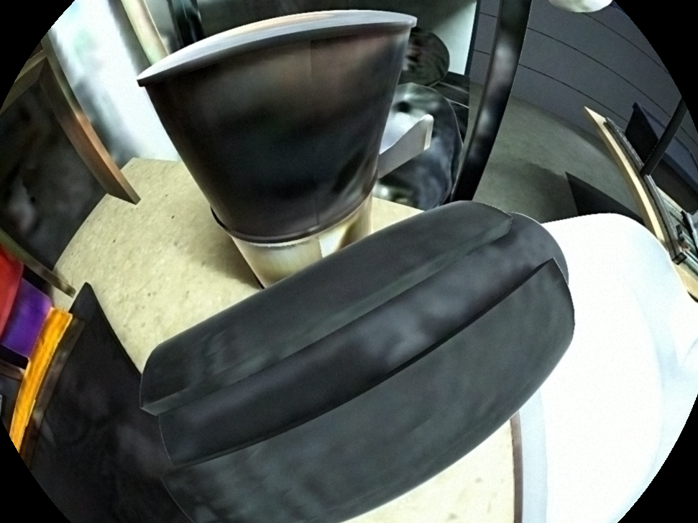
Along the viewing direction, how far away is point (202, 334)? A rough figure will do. 7 centimeters
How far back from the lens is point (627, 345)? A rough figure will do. 11 centimeters
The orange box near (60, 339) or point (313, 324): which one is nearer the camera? point (313, 324)
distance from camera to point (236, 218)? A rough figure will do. 9 centimeters
